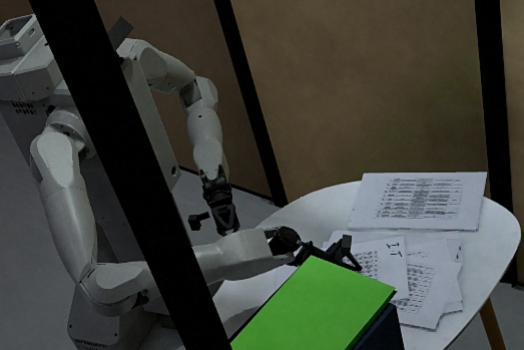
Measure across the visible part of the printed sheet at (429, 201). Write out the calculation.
True size ≈ 32.7 cm
Edge pixels: (355, 201), (480, 201)
Size in pixels = 480 - 355 = 125 px
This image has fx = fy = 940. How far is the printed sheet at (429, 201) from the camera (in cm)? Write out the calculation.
Depth = focal length · true size / size in pixels = 940 · 32.7 / 125 = 245.9 cm
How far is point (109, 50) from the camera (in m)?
1.091
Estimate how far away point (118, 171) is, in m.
1.187
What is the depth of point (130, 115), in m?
1.164
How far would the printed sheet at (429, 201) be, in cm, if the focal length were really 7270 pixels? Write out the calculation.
Depth = focal length · true size / size in pixels = 7270 · 32.7 / 125 = 1901.8 cm
